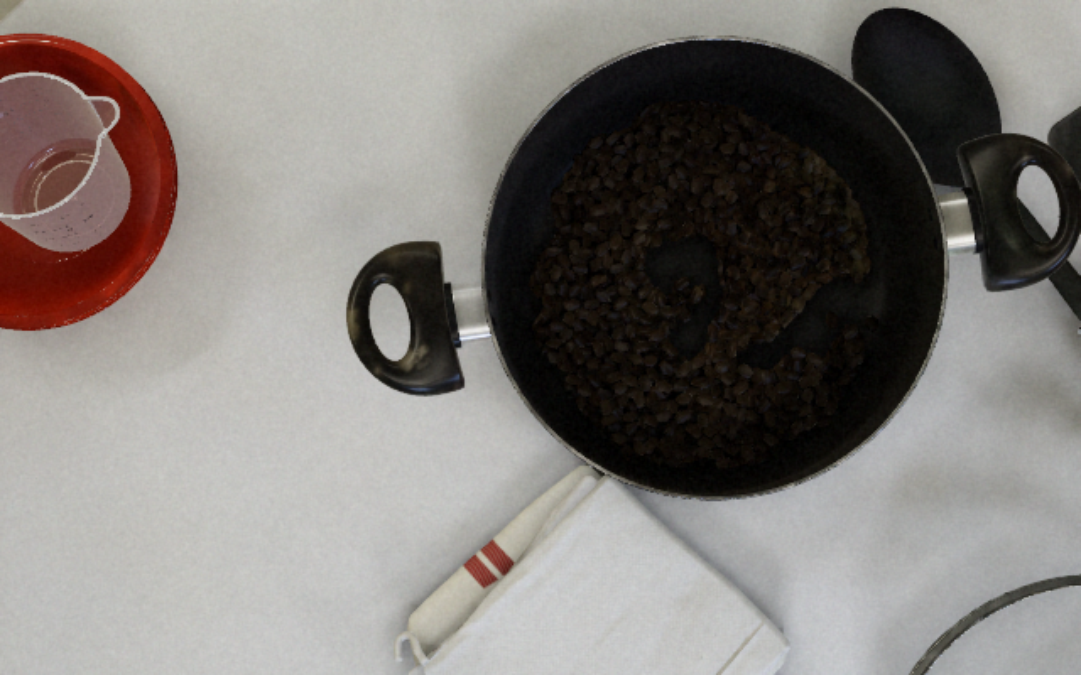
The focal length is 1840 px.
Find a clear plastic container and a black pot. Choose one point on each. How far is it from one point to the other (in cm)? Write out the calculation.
Clear plastic container: pixel (85, 188), depth ≈ 97.2 cm
Black pot: pixel (640, 75), depth ≈ 102.0 cm
Difference in the image plane ≈ 30.3 cm
Depth difference = 102.0 − 97.2 = 4.8 cm
Straight-line distance = √(difference in the image plane² + depth difference²) = √(30.3² + 4.8²) = 30.7 cm
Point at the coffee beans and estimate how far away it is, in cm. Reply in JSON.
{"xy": [597, 375], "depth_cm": 105.1}
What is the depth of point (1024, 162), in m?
0.955
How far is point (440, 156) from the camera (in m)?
1.075
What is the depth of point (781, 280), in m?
1.047
